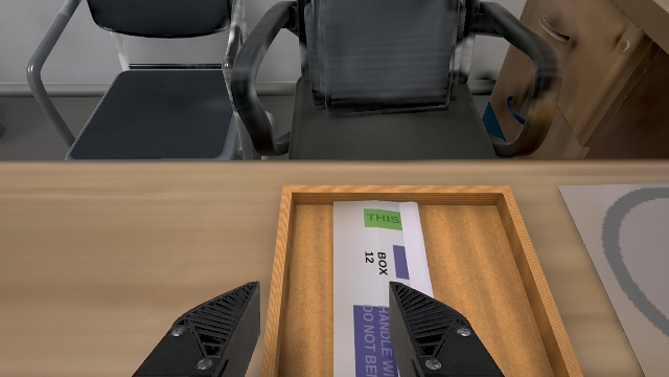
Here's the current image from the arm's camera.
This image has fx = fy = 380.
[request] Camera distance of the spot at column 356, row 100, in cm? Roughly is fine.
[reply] 91 centimeters
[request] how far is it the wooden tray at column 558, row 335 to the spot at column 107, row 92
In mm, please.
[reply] 1270 millimeters
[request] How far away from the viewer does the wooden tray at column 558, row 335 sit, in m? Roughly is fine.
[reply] 0.24 meters
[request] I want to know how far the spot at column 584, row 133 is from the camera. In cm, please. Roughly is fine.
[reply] 77 centimeters
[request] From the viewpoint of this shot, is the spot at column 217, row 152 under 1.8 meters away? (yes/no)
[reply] yes
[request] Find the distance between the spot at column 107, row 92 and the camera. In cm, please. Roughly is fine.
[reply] 114 centimeters
